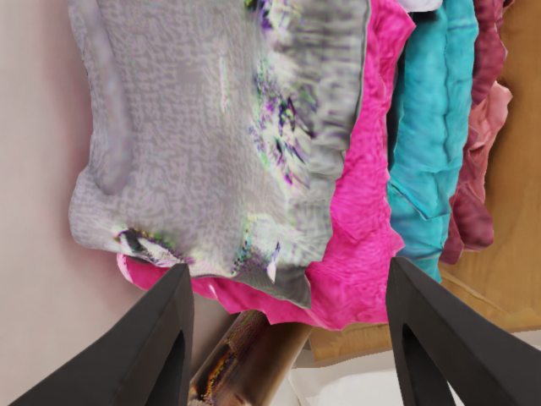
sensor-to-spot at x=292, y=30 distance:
6.1 in
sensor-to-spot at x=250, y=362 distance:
14.2 in
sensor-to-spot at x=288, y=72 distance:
6.4 in
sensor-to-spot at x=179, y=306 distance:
4.0 in
